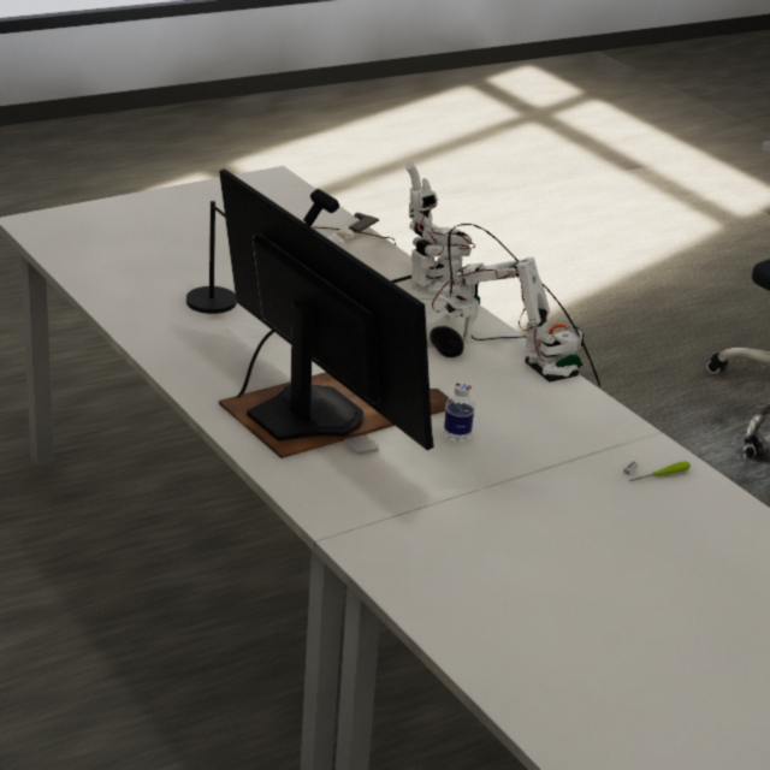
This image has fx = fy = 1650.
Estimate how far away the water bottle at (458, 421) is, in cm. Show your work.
Physical span ≈ 9.9 cm
Edges: (456, 442), (461, 397)
Span in the image = √((461 − 456)² + (442 − 397)²) = 45 px
Depth = focal length × physical span / span in the image = 1650 × 9.9 / 45 = 363.0 cm
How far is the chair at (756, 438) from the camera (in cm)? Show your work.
Physical span ≈ 13.3 cm
Edges: (756, 458), (757, 412)
Span in the image = √((757 − 756)² + (458 − 412)²) = 46 px
Depth = focal length × physical span / span in the image = 1650 × 13.3 / 46 = 477.1 cm
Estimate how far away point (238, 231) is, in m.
3.518
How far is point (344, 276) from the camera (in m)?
3.195
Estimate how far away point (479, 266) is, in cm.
370.8
